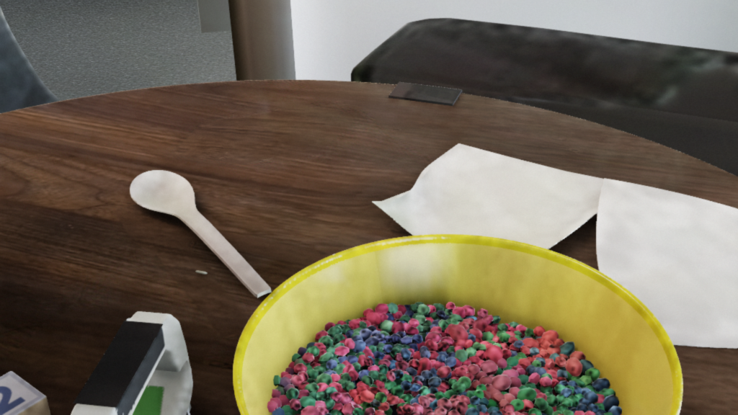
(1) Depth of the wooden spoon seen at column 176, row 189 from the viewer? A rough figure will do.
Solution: Estimated at 63 cm.
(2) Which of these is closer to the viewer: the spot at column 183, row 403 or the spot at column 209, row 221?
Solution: That would be the spot at column 183, row 403.
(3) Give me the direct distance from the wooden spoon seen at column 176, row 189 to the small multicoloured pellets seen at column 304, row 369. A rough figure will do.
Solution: Just about 24 cm.
